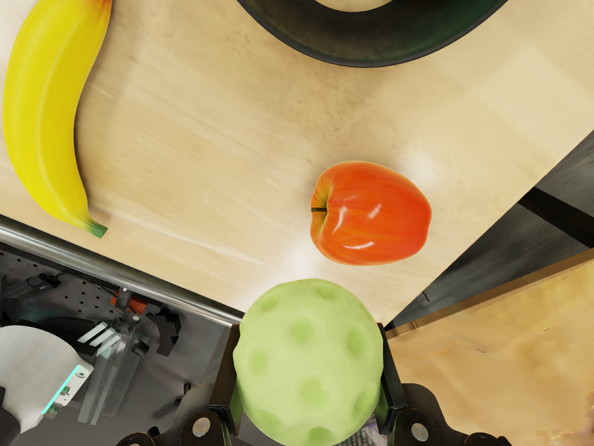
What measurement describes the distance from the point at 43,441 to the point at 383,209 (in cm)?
116.4

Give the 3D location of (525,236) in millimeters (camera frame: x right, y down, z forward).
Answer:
(1048, 61, 1251)

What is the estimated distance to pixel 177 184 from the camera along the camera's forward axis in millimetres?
240

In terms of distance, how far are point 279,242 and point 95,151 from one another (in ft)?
0.553

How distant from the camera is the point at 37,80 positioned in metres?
0.174

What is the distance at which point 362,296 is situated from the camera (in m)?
0.296

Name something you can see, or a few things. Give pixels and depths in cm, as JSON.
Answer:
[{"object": "red fruit", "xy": [348, 201], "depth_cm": 16.9}, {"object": "yellow banana", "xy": [46, 73], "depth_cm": 17.3}, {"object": "light green bumpy ball", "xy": [307, 331], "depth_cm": 9.8}]

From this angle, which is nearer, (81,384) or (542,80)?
(542,80)

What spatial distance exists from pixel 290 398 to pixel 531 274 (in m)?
0.556

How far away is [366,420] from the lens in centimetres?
10.0

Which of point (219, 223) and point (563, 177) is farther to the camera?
point (563, 177)

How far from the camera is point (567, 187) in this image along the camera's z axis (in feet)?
3.723

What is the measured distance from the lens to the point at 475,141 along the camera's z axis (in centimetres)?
21.6

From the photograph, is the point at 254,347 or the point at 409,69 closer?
the point at 254,347

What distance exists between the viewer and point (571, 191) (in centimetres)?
114.2

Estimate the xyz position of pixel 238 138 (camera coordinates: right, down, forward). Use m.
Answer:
(-0.046, -0.066, 0.220)

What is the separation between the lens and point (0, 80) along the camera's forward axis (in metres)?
0.206

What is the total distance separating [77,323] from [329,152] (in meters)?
0.594
